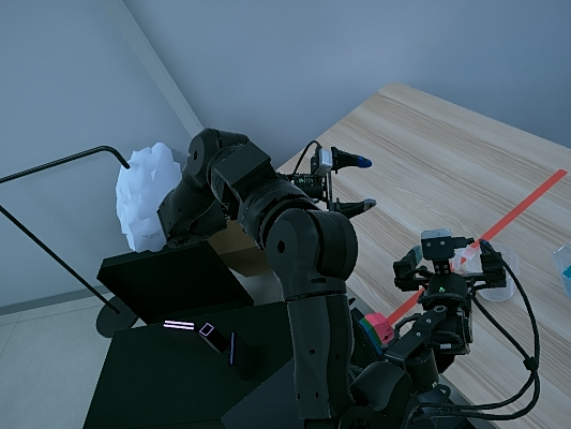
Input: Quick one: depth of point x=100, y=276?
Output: 2057 millimetres
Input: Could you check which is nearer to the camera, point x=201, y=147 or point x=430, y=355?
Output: point x=430, y=355
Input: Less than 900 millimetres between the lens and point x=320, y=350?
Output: yes
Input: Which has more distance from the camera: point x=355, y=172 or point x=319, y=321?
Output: point x=355, y=172
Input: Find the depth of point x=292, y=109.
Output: 1815 millimetres
